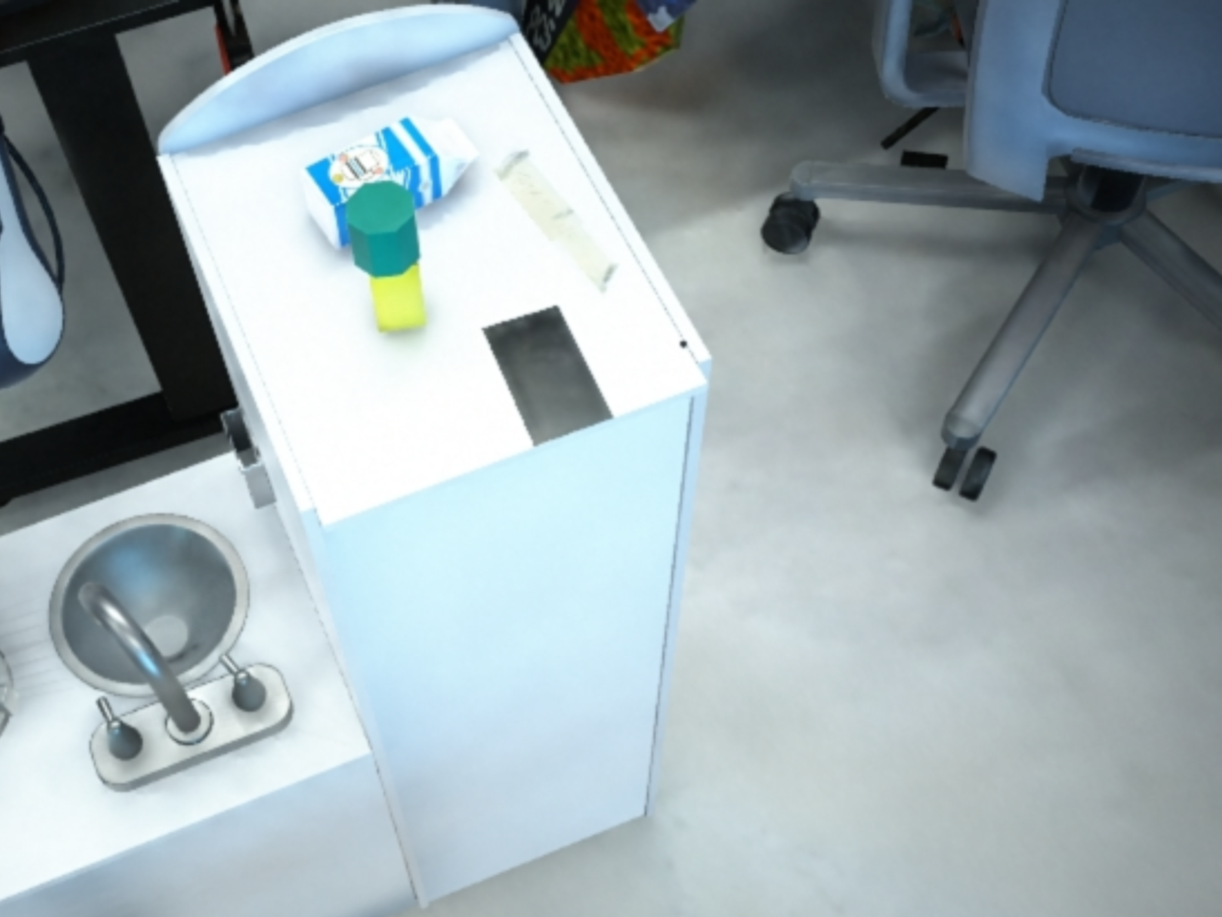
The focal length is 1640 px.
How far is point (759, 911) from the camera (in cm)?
161.2
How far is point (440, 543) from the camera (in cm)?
102.6
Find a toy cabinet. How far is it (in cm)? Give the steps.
Position in the image: (418, 30)
Edge pixels: (178, 114), (486, 9)
Apparent size = sqrt((486 - 178)^2 + (114 - 9)^2) = 325 px
Real size ≈ 21.1 cm
Distance = focal length * real size / apparent size = 1640 * 21.1 / 325 = 106.5 cm
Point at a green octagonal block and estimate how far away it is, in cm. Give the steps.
Position in the image: (371, 210)
Edge pixels: (375, 181), (389, 276)
Apparent size = sqrt((389 - 375)^2 + (276 - 181)^2) = 96 px
Real size ≈ 5.3 cm
Distance = focal length * real size / apparent size = 1640 * 5.3 / 96 = 90.5 cm
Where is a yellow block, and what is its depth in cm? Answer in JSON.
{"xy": [402, 306], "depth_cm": 96.4}
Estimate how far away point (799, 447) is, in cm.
186.7
